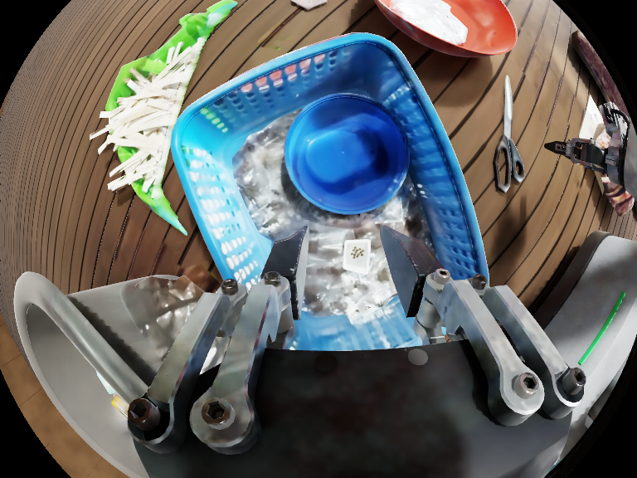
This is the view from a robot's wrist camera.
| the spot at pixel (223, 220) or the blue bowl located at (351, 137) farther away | The blue bowl located at (351, 137) |
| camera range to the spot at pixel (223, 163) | 34.0 centimeters |
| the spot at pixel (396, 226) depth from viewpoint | 33.5 centimeters |
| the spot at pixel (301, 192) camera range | 30.8 centimeters |
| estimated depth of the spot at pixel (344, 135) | 34.1 centimeters |
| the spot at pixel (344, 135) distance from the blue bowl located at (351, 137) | 1.1 centimeters |
